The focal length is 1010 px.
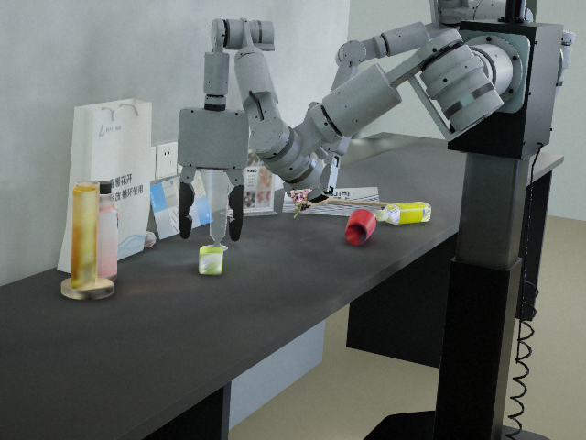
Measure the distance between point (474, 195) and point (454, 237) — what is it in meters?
1.40

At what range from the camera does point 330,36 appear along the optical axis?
3390mm

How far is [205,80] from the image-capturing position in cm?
217.4

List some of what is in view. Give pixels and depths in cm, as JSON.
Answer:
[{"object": "amber tube vase", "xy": [88, 248], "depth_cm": 202.3}, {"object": "green square bottle", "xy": [205, 257], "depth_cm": 224.9}, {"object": "yellow bottle", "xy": [415, 209], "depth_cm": 286.7}, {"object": "red cup", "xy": [358, 225], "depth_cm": 258.5}, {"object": "pink artificial flower", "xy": [296, 198], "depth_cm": 276.6}, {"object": "beige round stand", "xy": [104, 290], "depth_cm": 205.8}]

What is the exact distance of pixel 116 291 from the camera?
6.913 ft

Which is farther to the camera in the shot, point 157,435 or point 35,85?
point 35,85

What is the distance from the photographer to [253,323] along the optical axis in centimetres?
197.5

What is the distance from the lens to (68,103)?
219.8cm

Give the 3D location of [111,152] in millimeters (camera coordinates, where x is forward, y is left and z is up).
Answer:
(2203, 398, 147)

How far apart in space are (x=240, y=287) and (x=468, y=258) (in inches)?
21.52

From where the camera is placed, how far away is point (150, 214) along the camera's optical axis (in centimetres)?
256.8

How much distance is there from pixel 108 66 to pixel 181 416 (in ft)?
2.84

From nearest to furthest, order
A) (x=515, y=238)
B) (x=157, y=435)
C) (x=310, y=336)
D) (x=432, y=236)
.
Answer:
(x=157, y=435) → (x=515, y=238) → (x=432, y=236) → (x=310, y=336)

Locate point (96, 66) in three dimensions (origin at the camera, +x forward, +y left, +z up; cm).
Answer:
(226.8, 44.3, 34.6)

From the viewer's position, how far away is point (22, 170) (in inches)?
82.62

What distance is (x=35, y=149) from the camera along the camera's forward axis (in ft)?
6.97

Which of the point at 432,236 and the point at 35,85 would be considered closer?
the point at 35,85

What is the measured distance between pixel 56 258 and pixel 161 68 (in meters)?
0.57
